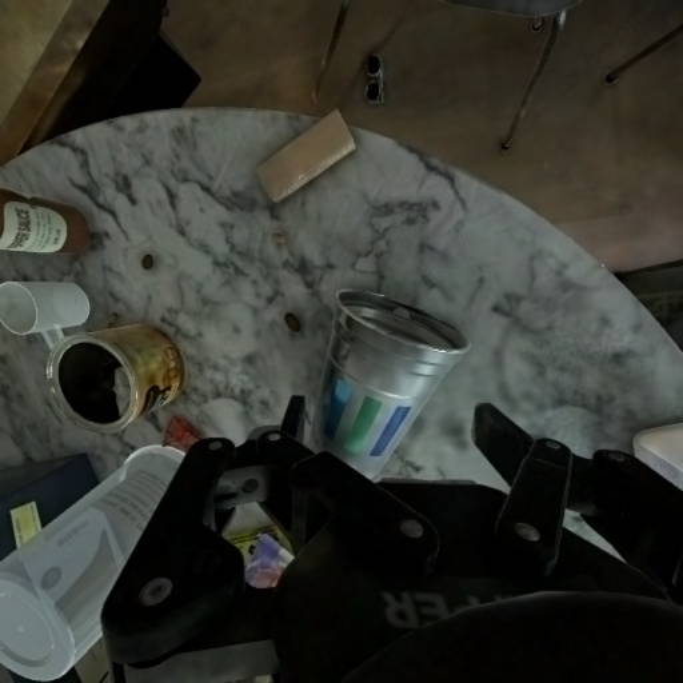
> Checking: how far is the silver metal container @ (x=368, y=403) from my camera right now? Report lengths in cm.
Looks like 19.1 cm.
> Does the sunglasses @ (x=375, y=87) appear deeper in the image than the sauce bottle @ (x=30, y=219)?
yes
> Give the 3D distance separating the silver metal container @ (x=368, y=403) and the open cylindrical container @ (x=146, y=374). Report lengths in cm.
Around 19.0 cm, point to point.
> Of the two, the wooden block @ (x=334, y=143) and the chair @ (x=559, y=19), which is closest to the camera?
The wooden block is nearer.
